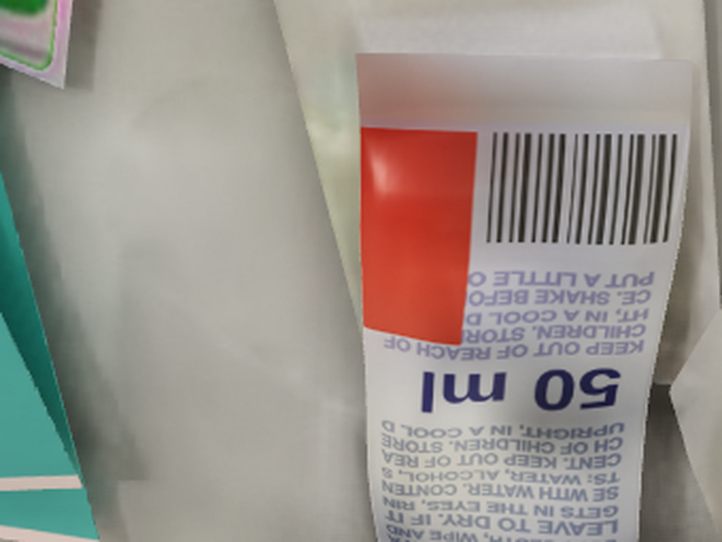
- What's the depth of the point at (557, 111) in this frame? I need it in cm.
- 14.3 centimetres
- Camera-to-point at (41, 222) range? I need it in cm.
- 15.8 centimetres
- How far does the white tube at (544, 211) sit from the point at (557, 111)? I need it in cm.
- 1.1 centimetres
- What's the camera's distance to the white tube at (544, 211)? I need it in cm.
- 14.4 centimetres
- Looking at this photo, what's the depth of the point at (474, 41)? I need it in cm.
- 14.3 centimetres
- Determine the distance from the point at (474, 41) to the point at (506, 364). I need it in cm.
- 3.5 centimetres
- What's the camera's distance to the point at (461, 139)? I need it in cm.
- 14.4 centimetres
